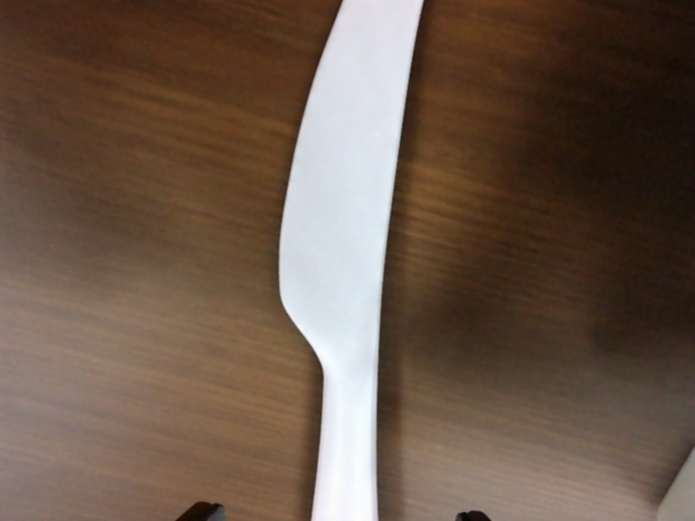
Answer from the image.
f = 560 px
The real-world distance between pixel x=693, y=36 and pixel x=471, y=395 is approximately 3 inches.
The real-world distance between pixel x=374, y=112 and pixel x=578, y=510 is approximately 4 inches.
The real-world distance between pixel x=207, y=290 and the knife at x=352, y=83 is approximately 2 inches.
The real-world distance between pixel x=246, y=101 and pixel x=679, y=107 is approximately 3 inches.
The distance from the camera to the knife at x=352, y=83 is 4 inches.
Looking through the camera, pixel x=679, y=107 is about 4 inches away.
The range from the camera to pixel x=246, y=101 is 4 inches.
